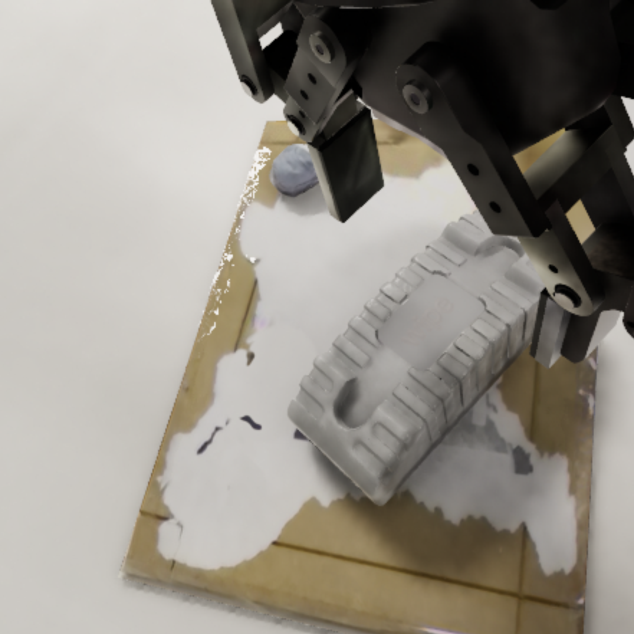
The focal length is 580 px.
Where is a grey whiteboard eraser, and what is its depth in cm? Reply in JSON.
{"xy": [417, 367], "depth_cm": 23.8}
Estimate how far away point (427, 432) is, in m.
0.242
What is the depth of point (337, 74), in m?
0.123
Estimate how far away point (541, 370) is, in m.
0.279
